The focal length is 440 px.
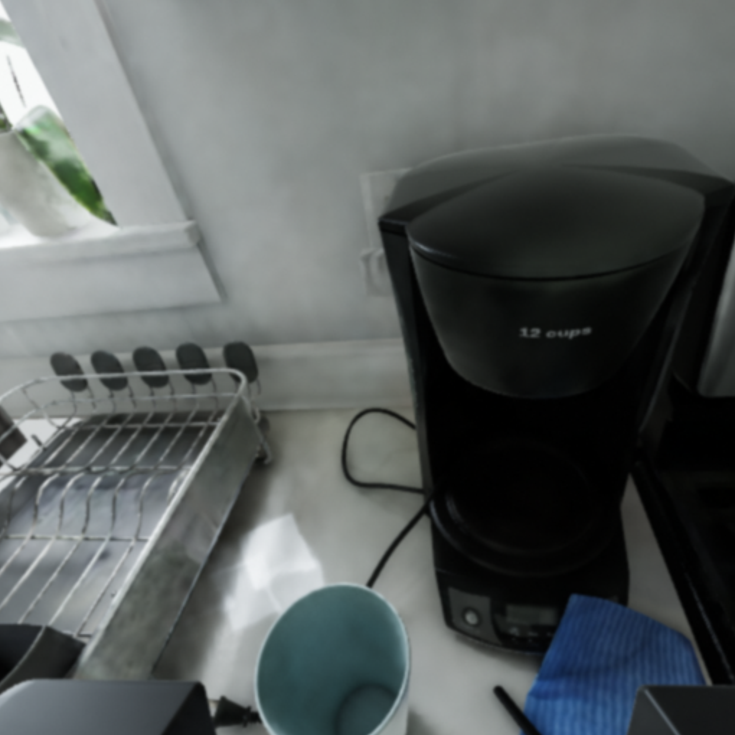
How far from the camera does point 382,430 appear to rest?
572 millimetres

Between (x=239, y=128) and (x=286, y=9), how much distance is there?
0.353ft

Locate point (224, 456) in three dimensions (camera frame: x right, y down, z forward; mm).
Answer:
(-141, 92, 445)

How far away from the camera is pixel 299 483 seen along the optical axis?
20.56 inches

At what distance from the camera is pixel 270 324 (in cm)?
59.7

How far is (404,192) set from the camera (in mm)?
306

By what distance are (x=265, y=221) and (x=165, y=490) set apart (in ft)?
1.100

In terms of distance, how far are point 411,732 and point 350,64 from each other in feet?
1.809

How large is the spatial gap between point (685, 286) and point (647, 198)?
7.3 centimetres

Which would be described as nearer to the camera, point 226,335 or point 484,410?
point 484,410

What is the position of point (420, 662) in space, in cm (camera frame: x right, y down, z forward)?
(4.5, 24.3, 34.0)

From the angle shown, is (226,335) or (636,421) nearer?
(636,421)

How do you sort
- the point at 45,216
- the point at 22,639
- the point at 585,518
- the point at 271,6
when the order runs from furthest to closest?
the point at 45,216 → the point at 271,6 → the point at 585,518 → the point at 22,639

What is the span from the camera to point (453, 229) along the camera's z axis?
0.236 meters

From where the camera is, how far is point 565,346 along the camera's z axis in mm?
222

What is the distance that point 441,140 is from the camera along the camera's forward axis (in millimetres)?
436

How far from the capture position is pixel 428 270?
24.2 centimetres

